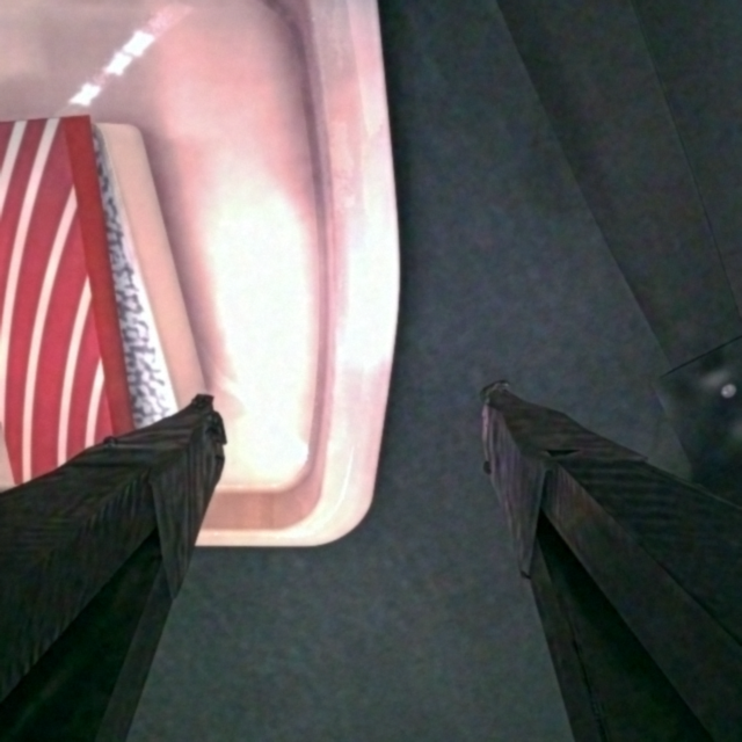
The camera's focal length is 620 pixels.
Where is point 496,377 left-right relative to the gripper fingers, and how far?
right: 4 centimeters
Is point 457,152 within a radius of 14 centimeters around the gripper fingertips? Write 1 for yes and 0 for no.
1
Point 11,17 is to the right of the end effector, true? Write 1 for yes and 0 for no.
0
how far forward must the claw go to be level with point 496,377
approx. 5 centimeters
